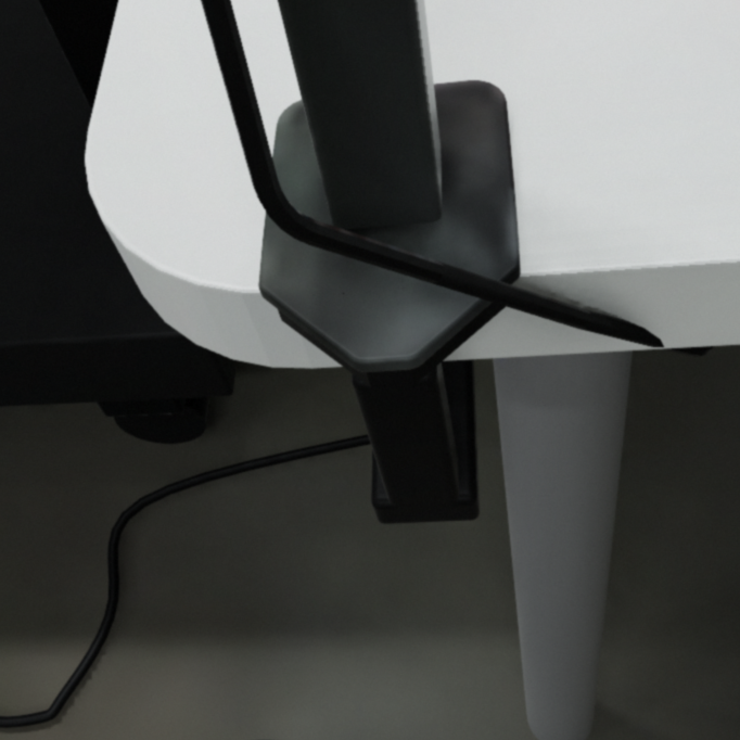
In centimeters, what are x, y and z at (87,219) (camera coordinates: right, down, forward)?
(-22.7, -12.1, 85.4)

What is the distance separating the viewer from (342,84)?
0.570 ft

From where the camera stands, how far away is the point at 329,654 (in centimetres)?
83.8

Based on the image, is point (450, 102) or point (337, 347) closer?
point (337, 347)

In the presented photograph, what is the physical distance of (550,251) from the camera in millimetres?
198

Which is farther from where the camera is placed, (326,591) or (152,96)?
(326,591)

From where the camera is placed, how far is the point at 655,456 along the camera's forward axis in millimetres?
888

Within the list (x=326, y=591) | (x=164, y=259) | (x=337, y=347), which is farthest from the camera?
(x=326, y=591)

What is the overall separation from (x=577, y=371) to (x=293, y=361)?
0.481ft

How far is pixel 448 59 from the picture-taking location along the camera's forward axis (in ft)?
0.753

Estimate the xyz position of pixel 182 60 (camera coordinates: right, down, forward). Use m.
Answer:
(-0.043, -0.070, 0.242)

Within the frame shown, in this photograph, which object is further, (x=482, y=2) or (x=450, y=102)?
(x=482, y=2)

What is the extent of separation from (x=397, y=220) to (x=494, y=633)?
2.216 ft

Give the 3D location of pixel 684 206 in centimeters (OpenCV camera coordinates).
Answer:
(5.8, -3.0, 19.9)

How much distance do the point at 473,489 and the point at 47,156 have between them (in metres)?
0.754

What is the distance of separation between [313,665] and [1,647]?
0.267 m

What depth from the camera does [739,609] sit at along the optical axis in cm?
81.2

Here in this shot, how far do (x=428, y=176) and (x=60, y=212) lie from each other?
72.8 cm

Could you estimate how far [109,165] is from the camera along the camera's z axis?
8.97 inches

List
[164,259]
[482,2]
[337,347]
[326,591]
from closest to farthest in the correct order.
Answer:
[337,347] < [164,259] < [482,2] < [326,591]

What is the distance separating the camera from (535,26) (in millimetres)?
231

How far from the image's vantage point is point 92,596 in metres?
0.895

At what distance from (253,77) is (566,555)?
0.982 feet
